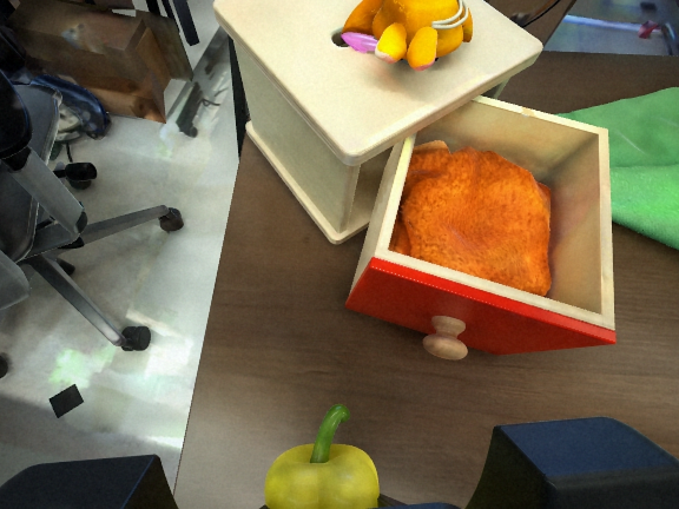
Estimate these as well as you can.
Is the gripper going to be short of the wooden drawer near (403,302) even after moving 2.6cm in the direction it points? yep
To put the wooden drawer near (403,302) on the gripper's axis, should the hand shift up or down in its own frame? Go up.
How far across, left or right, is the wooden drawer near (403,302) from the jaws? 5.0cm right, more or less.
